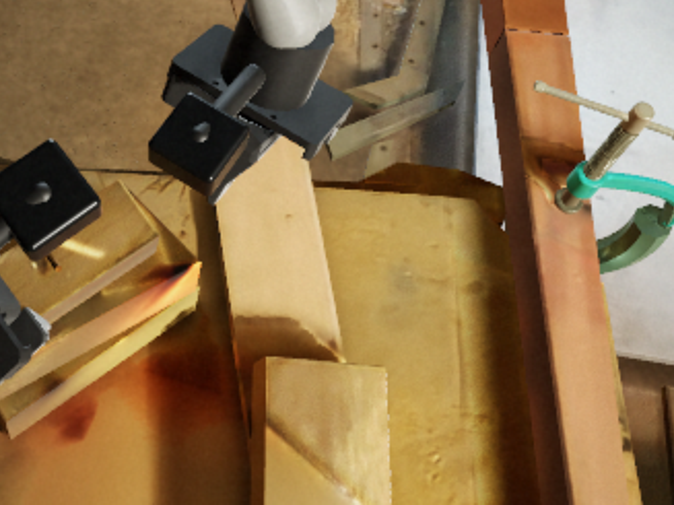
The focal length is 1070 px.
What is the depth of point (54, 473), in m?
0.687
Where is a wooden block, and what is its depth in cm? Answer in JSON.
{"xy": [36, 405], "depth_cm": 67.4}
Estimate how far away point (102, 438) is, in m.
0.701
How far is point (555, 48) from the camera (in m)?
0.833
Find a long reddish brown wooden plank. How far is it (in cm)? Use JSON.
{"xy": [571, 475], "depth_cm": 66.4}
